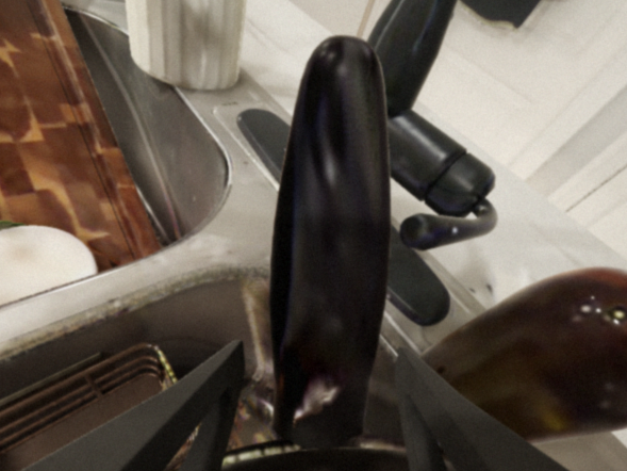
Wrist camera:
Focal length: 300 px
Depth estimate for the black tap lever handle at (449,198), please. I need it in cm. 16.9
Tell me the distance from the camera to pixel (182,263). I need it in cm. 18.2
Estimate depth: pixel (372,436). I need it in cm. 11.4
Find the distance between the wire sink caddy at (32,447) and the camera. I need it in cm. 18.2
which is deeper pixel (102,79) or pixel (53,370) pixel (102,79)
Need to know if pixel (597,413) is further from the camera than pixel (65,402). Reply YES or NO. NO.
